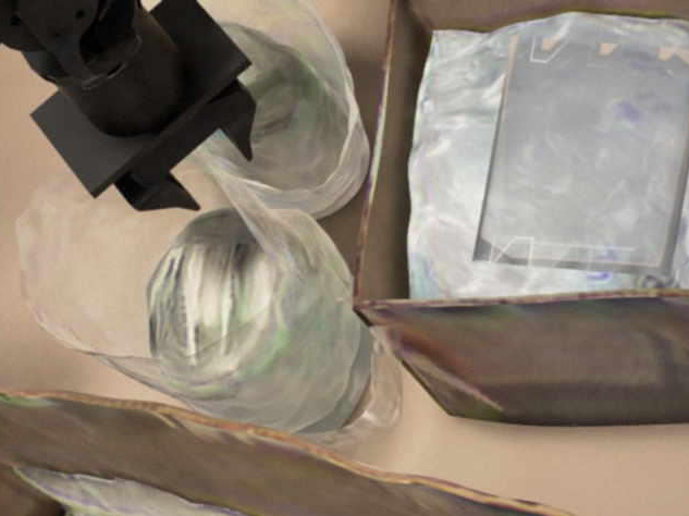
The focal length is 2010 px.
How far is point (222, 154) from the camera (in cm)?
117.1
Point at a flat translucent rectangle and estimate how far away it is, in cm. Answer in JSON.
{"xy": [558, 125], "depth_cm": 102.2}
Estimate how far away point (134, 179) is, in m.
1.00
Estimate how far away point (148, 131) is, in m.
0.99
